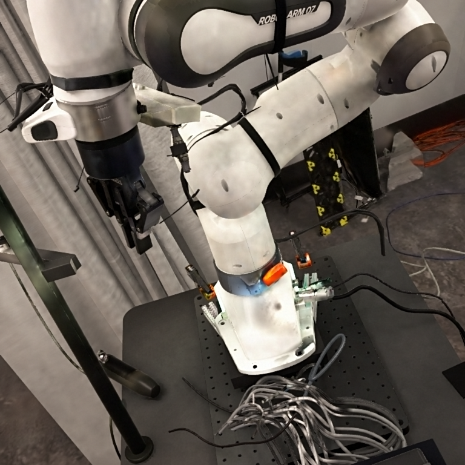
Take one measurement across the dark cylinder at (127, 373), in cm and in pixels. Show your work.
Real span ≈ 3.9 cm
Edges: (121, 384), (132, 366)
Span in pixels = √((132 - 121)² + (384 - 366)²) = 21 px
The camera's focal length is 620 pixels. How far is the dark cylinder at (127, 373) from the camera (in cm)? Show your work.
Depth = focal length × real span / span in pixels = 620 × 3.9 / 21 = 115.1 cm
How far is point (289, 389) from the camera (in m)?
1.049
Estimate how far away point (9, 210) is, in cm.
78.0
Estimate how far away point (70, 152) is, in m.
1.423
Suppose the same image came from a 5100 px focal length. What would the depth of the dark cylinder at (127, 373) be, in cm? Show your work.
Depth = focal length × real span / span in pixels = 5100 × 3.9 / 21 = 947.1 cm
